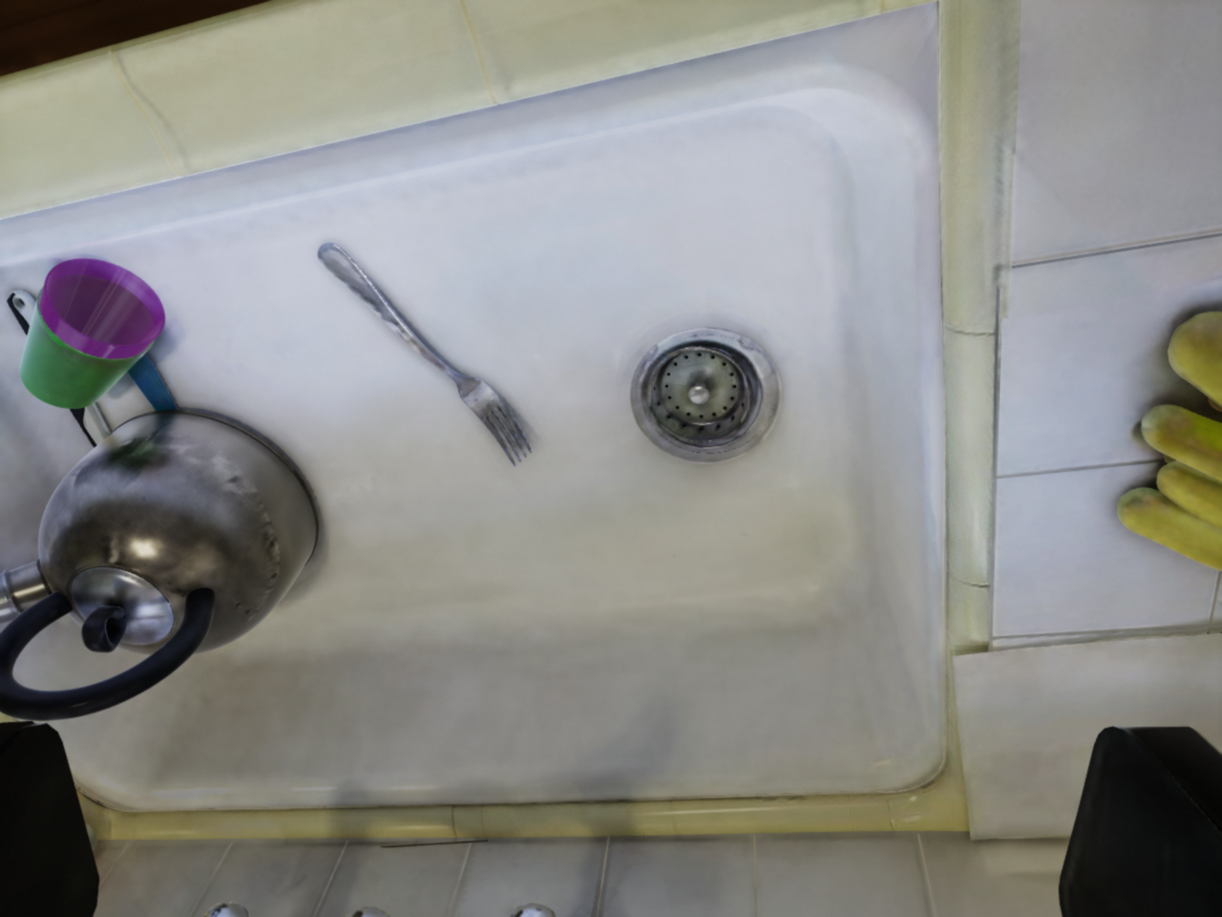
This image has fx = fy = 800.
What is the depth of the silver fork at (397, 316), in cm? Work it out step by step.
Actual span ≈ 20.5 cm
Opposite edges: (326, 242), (523, 447)
Apparent span = √((523 - 326)² + (447 - 242)²) = 284 px
Depth = focal length × actual span / apparent span = 800 × 20.5 / 284 = 57.7 cm
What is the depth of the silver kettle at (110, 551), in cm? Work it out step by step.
Actual span ≈ 16.3 cm
Opposite edges: (52, 493), (209, 651)
Apparent span = √((209 - 52)² + (651 - 493)²) = 223 px
Depth = focal length × actual span / apparent span = 800 × 16.3 / 223 = 58.5 cm
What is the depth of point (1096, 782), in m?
0.066
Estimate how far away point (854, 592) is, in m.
0.651
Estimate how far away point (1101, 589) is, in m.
0.427
